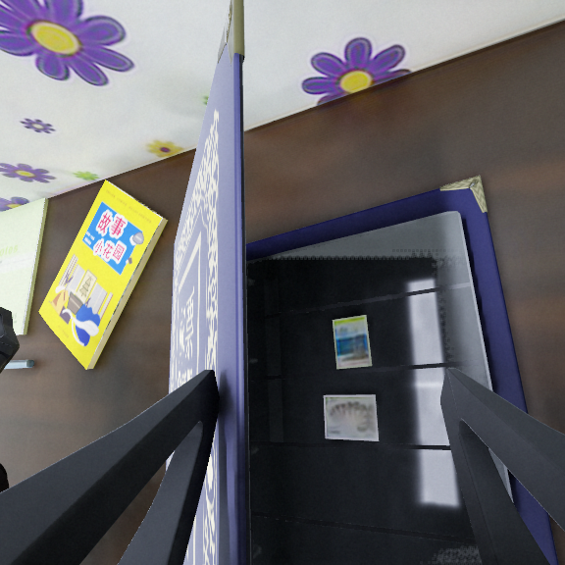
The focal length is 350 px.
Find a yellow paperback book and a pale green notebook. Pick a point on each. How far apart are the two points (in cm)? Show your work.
Yellow paperback book: pixel (97, 248), depth: about 45.4 cm
Pale green notebook: pixel (0, 281), depth: about 55.9 cm
Gap across the image: about 22.6 cm
Depth gap = 55.9 - 45.4 = 10.5 cm
Straight-line distance = sqrt(gap across the image^2 + depth gap^2) = sqrt(22.6^2 + 10.5^2) = 24.9 cm
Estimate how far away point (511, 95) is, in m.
0.28
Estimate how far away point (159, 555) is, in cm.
7.8
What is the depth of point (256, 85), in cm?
33.0
